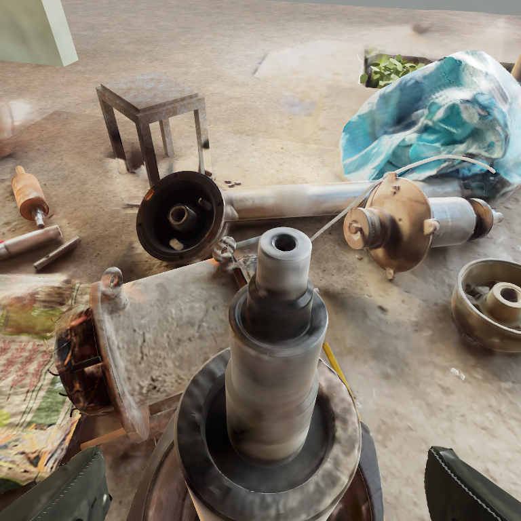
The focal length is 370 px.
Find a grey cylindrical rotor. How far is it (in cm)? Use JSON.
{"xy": [270, 394], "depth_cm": 14.4}
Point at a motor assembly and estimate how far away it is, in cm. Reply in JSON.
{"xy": [394, 245], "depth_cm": 91.2}
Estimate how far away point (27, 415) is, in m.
0.717
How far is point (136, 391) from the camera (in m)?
0.546
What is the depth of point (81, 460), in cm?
8.1
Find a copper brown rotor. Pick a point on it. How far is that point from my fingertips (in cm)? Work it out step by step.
Where the fingertips would meet: pixel (265, 467), depth ≈ 9.0 cm
Copper brown rotor: pixel (33, 206), depth ≈ 112.3 cm
Forward = object depth − fingertip depth = 112.3 − 9.0 = 103.3 cm
Right of the fingertips ≈ -69.8 cm
Down from the fingertips ≈ -21.6 cm
Distance = √(forward² + right² + down²) = √(103.3² + (-69.8)² + (-21.6)²) = 126.5 cm
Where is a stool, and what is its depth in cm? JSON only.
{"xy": [139, 101], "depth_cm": 106.5}
